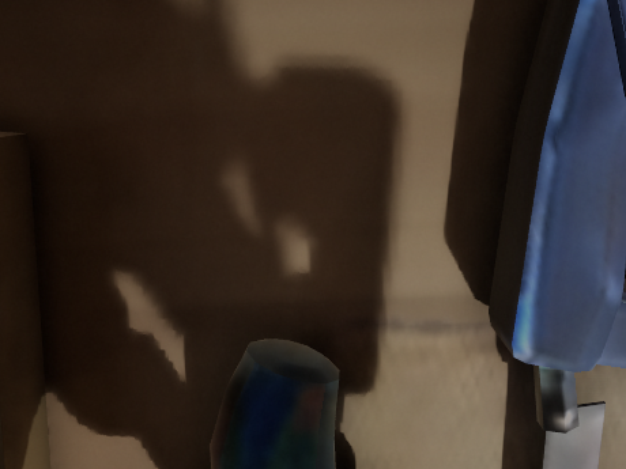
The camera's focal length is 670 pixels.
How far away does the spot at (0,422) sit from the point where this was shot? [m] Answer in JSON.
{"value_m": 0.137}
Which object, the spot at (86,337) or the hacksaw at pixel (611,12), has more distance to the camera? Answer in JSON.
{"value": "spot at (86,337)"}
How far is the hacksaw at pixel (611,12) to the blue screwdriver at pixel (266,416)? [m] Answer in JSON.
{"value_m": 0.095}
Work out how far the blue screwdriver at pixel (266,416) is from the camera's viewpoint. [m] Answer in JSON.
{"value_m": 0.128}
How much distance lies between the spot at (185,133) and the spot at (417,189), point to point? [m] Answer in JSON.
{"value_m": 0.051}
